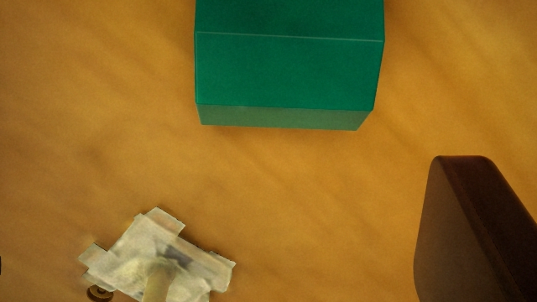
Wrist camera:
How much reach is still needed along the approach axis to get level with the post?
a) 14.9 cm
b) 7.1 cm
b
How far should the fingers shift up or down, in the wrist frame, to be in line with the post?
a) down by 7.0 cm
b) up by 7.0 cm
a
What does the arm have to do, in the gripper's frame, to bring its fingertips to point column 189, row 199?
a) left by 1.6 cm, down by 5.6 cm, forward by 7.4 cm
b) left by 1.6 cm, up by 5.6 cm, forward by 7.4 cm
a
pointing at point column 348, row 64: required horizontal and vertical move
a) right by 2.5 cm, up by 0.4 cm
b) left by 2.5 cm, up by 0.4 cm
a
